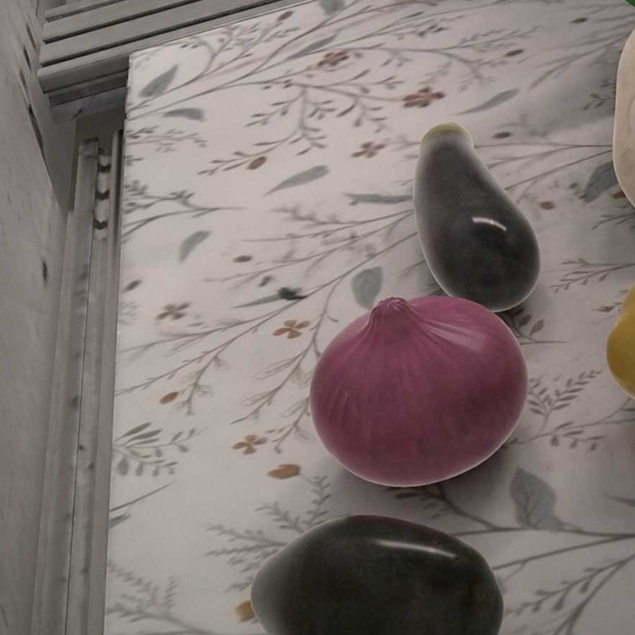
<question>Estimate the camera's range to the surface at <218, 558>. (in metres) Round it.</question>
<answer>About 0.77 m.</answer>
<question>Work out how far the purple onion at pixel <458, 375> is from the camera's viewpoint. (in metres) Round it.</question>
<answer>About 0.74 m.</answer>
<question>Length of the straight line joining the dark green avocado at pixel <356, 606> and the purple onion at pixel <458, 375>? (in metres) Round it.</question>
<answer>About 0.12 m.</answer>
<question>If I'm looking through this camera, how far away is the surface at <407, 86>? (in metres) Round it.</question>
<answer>About 1.04 m.</answer>
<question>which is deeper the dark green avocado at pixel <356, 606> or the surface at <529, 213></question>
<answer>The surface at <529, 213>.</answer>
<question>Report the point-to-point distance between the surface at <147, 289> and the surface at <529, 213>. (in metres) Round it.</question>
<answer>About 0.17 m.</answer>
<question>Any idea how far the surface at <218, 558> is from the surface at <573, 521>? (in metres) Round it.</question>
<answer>About 0.13 m.</answer>
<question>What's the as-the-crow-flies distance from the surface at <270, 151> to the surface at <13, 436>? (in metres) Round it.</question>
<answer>About 0.18 m.</answer>
